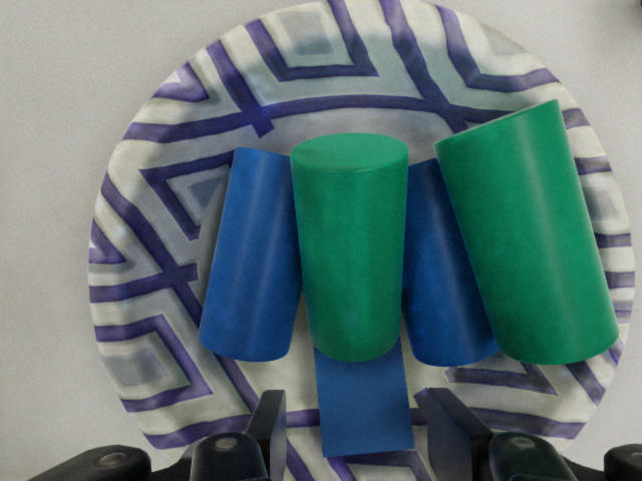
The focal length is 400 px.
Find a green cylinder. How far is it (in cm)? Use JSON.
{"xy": [356, 189], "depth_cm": 9.0}
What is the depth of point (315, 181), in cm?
9.2
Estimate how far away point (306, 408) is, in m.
0.14
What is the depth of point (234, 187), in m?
0.12
